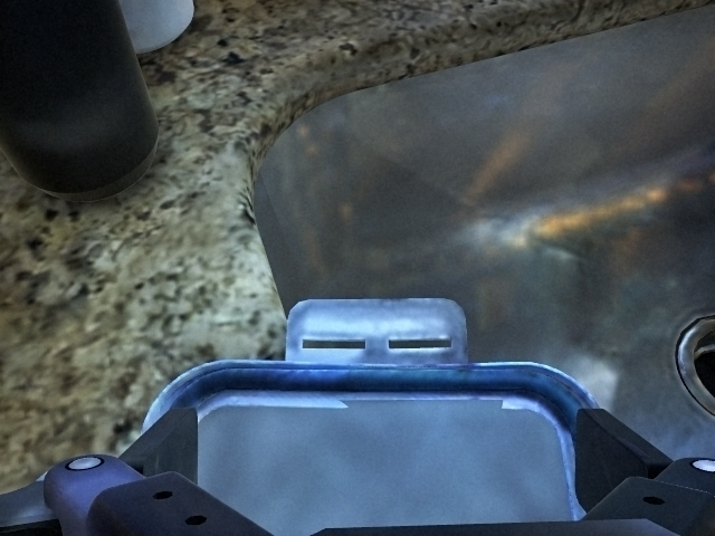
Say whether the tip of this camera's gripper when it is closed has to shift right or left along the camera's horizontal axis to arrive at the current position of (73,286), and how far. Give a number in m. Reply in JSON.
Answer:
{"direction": "left", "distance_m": 0.136}

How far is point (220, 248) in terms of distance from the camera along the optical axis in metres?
0.30

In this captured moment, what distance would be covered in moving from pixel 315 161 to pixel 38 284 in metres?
0.22

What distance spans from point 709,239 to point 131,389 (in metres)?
0.55

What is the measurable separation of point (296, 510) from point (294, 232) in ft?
0.92

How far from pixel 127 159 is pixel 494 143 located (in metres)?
0.31

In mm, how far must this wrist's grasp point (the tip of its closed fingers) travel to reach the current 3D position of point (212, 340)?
135

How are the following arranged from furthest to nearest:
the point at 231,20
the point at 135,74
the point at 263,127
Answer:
the point at 231,20 > the point at 263,127 > the point at 135,74

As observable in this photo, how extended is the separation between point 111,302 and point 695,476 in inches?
9.80

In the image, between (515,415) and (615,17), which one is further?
(615,17)

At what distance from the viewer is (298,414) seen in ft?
0.82

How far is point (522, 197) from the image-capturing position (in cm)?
57.4

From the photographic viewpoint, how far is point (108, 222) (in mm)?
309

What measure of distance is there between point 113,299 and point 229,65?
0.16 meters

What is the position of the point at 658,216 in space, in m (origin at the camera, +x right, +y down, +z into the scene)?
(0.291, -0.050, 0.615)

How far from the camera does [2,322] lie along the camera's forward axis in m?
0.28

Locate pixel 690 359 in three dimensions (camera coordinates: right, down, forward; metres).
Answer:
(0.282, 0.077, 0.539)

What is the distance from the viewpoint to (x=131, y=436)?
25.3 centimetres

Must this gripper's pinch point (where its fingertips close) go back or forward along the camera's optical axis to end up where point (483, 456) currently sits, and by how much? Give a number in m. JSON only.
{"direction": "forward", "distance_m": 0.080}

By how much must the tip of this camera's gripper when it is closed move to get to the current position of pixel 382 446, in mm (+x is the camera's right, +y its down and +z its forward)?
(3, 26, 83)

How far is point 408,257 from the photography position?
0.57 meters

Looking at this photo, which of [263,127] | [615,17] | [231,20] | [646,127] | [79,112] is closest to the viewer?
[79,112]

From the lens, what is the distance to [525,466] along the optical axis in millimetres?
238

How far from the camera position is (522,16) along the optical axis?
395 millimetres

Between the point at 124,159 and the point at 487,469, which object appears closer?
the point at 487,469

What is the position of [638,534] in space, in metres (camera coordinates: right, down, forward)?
(0.012, 0.012, 0.028)
